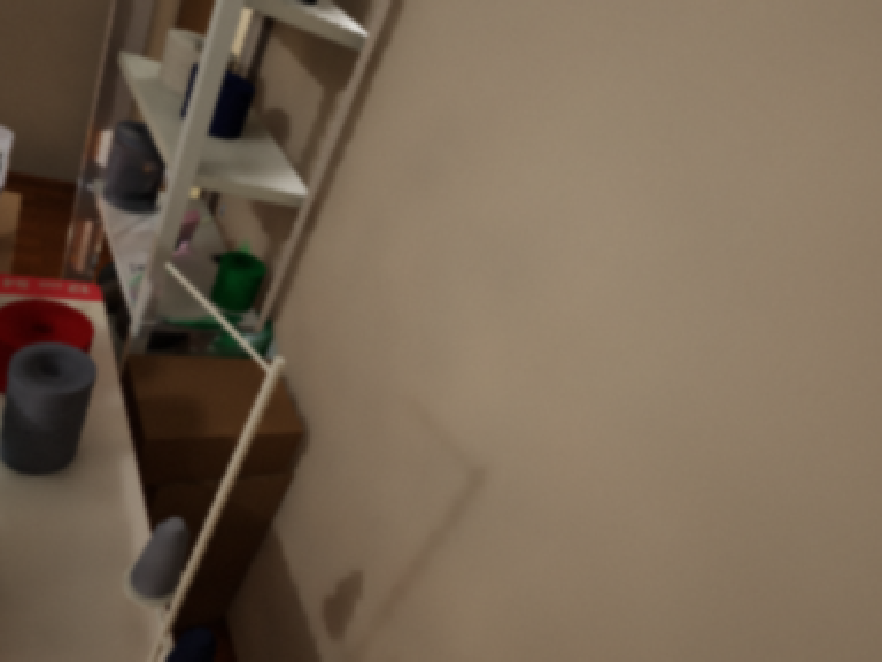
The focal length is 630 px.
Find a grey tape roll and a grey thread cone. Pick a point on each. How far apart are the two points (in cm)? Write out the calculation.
Grey tape roll: at (56, 412), depth ≈ 103.2 cm
Grey thread cone: at (164, 564), depth ≈ 85.5 cm
Offset across the image ≈ 30.6 cm
Depth offset = 103.2 - 85.5 = 17.7 cm
Distance = sqrt(offset across the image^2 + depth offset^2) = sqrt(30.6^2 + 17.7^2) = 35.4 cm
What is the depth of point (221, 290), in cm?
166.3
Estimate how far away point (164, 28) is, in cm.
282.0
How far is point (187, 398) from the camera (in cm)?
140.6
